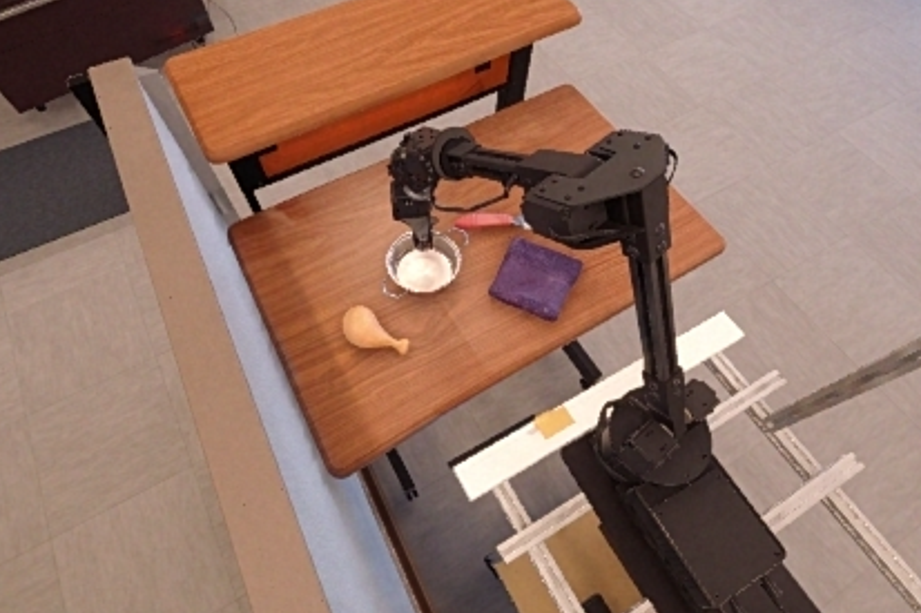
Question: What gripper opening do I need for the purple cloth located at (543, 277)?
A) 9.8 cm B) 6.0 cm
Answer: A) 9.8 cm

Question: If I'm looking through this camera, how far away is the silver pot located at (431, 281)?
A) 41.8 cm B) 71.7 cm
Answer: B) 71.7 cm

